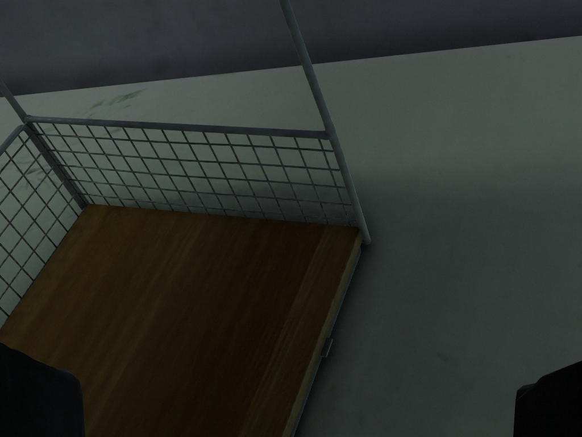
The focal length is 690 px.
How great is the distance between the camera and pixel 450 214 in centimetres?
37.4

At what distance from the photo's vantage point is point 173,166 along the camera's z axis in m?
0.472

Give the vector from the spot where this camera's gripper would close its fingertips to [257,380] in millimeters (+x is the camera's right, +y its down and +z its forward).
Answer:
(-16, 55, 225)

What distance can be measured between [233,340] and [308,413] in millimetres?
53

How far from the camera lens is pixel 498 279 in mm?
338

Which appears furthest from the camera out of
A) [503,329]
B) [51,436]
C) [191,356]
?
[191,356]

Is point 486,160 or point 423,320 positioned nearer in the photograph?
point 423,320

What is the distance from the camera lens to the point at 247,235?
38.8 cm

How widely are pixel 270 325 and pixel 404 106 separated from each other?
18.5cm

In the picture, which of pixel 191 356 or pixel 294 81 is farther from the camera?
pixel 294 81

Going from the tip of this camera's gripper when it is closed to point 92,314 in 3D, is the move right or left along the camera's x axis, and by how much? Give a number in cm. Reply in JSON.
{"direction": "left", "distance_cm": 11.1}

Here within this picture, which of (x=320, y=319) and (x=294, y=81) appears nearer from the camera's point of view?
(x=320, y=319)

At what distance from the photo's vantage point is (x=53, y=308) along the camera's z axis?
15.48 inches

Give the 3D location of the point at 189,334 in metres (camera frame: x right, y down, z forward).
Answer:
(-0.052, 0.059, 0.352)

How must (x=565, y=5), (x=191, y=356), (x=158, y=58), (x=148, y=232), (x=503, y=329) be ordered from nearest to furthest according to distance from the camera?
(x=503, y=329) → (x=191, y=356) → (x=148, y=232) → (x=565, y=5) → (x=158, y=58)

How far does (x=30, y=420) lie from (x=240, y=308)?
0.277 m

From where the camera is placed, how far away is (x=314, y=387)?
1.071ft

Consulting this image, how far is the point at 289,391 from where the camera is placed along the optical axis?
31.2 cm

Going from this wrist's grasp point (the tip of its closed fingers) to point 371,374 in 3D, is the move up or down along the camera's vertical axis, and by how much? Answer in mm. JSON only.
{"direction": "down", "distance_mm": 53}

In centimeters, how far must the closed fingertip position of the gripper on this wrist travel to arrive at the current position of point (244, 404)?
22.9

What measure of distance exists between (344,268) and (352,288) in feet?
0.047

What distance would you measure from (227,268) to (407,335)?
105 mm

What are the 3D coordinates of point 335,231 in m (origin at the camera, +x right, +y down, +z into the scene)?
(0.024, 0.007, 0.370)

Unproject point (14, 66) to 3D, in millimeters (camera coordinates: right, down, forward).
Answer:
(-238, -130, 589)

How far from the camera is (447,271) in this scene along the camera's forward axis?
349mm

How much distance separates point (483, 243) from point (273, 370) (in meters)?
0.127

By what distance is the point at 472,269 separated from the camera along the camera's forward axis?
34.6 centimetres
